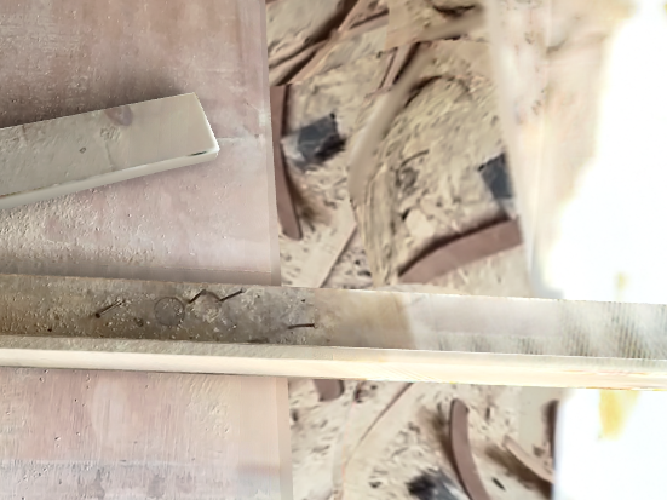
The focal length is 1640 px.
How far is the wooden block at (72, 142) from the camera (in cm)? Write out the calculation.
Actual size ≈ 6.0 cm
Endpoints: (67, 116), (82, 190)
Apparent size = √((82 - 67)² + (190 - 116)²) = 76 px
Distance = focal length · actual size / apparent size = 1640 · 6.0 / 76 = 129.5 cm
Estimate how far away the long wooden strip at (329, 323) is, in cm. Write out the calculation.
Actual size ≈ 7.4 cm
Endpoints: (328, 378), (331, 288)
Apparent size = √((331 - 328)² + (378 - 288)²) = 90 px
Distance = focal length · actual size / apparent size = 1640 · 7.4 / 90 = 134.8 cm
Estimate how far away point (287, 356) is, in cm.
124.9
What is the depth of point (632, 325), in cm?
135.4
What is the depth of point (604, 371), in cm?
129.4
